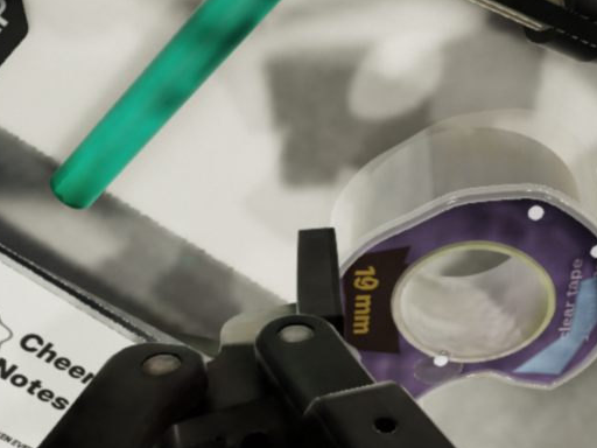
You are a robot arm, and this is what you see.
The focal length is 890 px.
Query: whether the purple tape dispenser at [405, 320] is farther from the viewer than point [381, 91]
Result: No.
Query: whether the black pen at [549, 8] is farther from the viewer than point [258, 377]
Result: Yes.
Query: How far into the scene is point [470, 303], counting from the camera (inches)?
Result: 7.0 inches.
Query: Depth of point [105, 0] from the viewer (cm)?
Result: 17.9 centimeters.
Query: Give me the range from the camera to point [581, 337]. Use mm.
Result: 163 millimeters.
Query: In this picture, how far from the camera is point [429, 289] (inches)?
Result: 7.1 inches.
